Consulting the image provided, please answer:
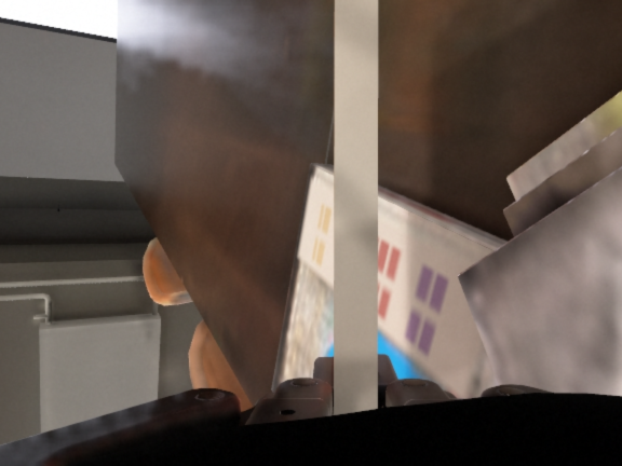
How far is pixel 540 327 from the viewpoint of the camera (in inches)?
8.30

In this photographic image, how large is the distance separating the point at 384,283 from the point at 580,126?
0.191 meters

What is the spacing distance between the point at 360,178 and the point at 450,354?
0.814ft

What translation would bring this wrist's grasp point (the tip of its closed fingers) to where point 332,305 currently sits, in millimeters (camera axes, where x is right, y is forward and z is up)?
(8, 315, -23)

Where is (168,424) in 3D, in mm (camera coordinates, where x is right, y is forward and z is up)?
(-24, 84, -33)

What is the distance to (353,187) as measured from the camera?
0.334 ft

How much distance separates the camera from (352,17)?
0.102 metres

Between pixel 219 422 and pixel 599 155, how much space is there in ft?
0.641

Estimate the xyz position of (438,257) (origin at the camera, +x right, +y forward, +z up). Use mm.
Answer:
(89, 328, -17)

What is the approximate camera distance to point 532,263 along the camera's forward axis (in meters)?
0.214

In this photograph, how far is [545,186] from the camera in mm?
227

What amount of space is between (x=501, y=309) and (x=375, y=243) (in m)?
0.156

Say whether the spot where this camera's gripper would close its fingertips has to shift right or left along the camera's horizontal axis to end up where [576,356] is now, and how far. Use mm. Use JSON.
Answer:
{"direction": "right", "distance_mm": 99}

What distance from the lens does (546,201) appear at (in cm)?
22.6

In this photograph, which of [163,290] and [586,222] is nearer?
[586,222]

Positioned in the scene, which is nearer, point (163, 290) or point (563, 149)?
point (563, 149)

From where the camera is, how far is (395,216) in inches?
14.64

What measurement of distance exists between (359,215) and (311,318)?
0.405 metres

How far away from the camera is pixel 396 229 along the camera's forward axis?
37.0 cm

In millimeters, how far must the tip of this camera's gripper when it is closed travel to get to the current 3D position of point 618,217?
125

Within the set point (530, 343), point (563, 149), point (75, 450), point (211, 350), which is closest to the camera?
point (75, 450)

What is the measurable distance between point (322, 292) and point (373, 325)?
1.237 feet

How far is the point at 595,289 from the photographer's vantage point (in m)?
0.188

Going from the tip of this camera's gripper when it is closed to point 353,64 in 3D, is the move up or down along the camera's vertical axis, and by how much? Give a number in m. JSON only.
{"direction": "up", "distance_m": 0.083}

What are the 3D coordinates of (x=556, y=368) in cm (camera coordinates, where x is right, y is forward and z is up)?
(10.8, 20.4, -5.9)

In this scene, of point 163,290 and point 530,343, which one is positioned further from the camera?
point 163,290

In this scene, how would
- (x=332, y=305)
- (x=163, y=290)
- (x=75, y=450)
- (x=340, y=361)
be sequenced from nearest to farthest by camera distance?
(x=75, y=450)
(x=340, y=361)
(x=332, y=305)
(x=163, y=290)
